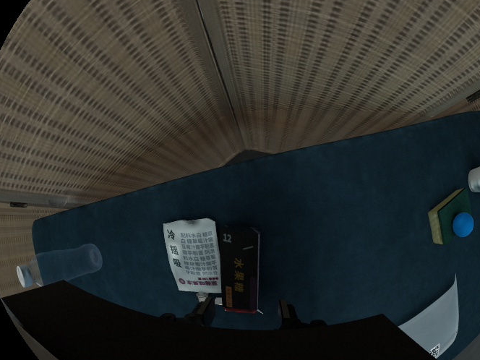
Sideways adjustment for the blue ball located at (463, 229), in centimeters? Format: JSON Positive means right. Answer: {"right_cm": 35.9}
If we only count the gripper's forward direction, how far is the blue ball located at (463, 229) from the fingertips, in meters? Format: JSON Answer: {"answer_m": 0.045}
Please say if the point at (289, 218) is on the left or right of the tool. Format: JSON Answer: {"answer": "right"}
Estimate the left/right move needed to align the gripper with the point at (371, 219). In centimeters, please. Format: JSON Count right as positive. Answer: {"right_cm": 18.7}
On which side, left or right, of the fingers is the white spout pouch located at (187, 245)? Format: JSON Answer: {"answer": "left"}
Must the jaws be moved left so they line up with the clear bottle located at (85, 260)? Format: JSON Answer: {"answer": true}
